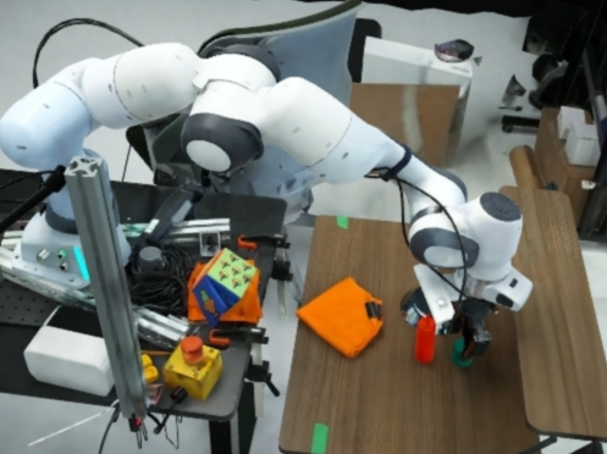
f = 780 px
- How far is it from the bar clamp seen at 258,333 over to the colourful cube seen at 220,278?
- 0.12 metres
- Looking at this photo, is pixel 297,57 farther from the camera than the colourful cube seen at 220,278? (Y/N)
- Y
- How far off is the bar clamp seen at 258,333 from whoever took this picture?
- 1.42 metres
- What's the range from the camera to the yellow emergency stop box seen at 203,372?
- 1.34 metres
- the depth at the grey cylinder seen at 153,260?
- 1.50 metres
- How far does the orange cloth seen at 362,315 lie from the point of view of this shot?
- 1.54 metres
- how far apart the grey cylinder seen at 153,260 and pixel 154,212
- 0.27 metres
